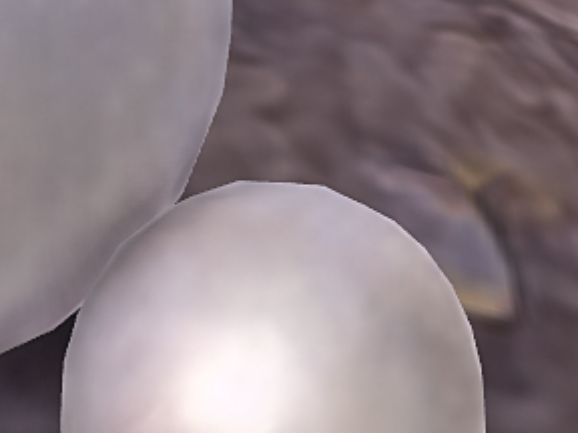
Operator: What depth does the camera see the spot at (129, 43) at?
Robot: ~11.3 cm
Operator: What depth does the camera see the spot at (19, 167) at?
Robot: ~10.5 cm
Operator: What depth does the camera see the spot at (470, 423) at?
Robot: ~11.0 cm
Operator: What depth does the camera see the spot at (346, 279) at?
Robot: ~10.7 cm
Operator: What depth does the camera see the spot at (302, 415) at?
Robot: ~9.9 cm
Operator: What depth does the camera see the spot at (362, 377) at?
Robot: ~10.1 cm
